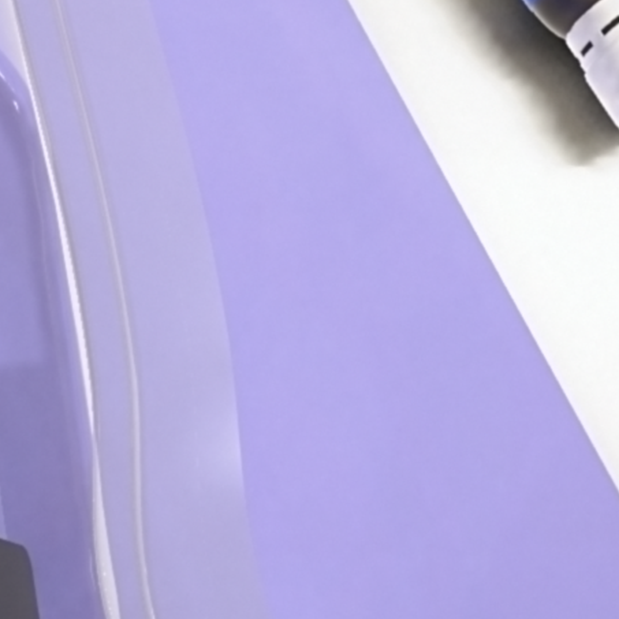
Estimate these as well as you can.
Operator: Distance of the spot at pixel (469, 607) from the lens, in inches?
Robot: 7.2 in.
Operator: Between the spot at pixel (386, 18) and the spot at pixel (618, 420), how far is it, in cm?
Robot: 5.9 cm.
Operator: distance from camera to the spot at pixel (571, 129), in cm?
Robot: 19.7 cm.
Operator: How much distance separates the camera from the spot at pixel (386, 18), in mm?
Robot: 198 mm.
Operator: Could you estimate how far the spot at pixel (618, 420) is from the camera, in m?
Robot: 0.190 m.
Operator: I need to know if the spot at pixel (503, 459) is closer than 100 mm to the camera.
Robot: No.
